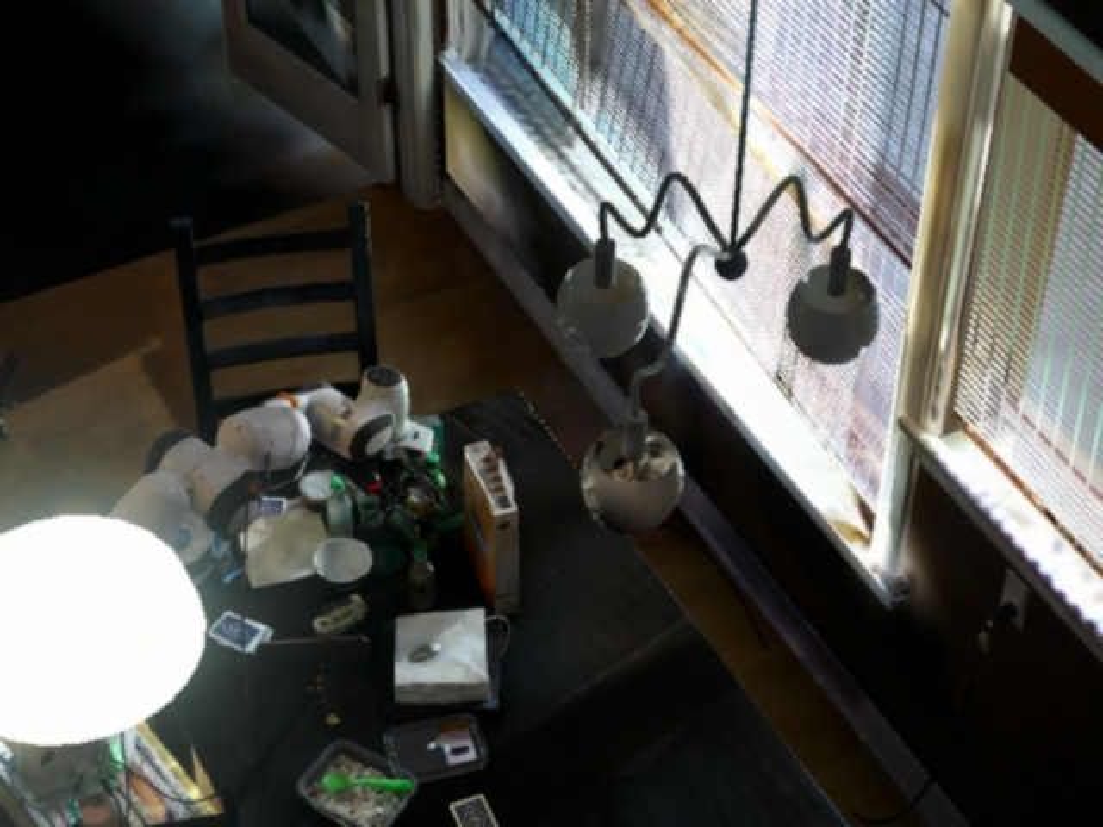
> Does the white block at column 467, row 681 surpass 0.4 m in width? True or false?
false
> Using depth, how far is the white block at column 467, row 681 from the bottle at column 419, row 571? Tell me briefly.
Roughly 0.26 m in a straight line.
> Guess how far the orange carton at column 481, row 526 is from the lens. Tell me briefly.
I'd say 4.36 m.
